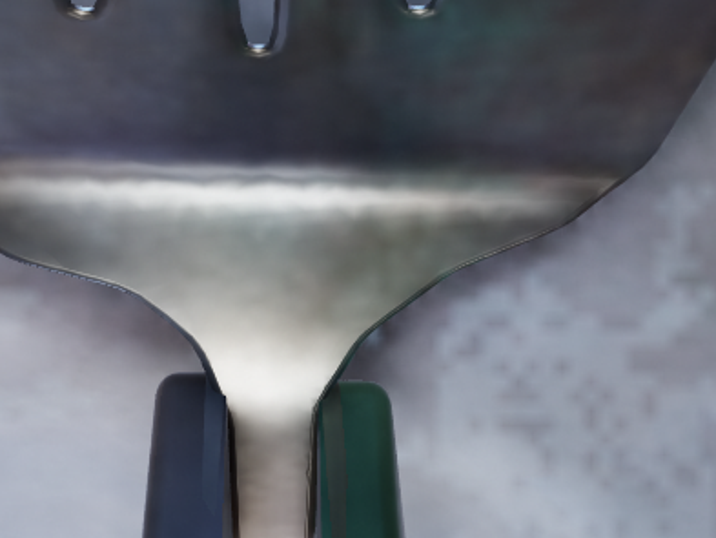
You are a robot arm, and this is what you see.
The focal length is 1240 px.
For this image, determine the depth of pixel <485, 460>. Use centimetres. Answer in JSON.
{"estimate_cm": 13.1}
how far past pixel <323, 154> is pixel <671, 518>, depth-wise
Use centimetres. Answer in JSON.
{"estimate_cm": 3.0}
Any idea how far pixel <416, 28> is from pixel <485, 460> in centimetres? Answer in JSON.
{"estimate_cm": 6.2}
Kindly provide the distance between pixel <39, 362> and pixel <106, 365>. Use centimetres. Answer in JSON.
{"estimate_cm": 0.8}
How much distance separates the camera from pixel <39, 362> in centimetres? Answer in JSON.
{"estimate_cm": 13.7}
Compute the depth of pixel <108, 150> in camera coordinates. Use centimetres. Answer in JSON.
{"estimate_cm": 9.5}
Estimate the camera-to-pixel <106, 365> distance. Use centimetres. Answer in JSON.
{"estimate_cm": 13.6}
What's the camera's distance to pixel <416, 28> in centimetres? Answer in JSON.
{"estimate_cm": 8.1}
